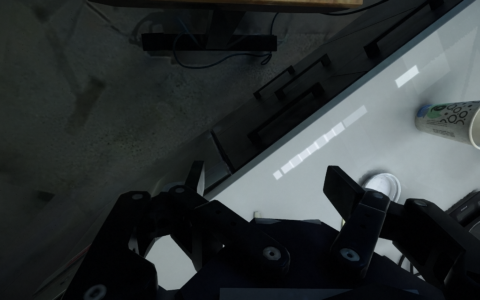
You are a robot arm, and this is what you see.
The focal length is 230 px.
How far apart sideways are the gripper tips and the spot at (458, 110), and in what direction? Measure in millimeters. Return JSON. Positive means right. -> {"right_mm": 378}
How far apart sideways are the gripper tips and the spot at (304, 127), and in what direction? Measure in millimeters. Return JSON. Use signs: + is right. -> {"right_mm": 122}
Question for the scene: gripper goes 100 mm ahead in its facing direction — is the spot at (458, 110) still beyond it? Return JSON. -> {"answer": true}
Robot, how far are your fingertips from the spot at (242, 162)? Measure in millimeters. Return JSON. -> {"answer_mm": 326}
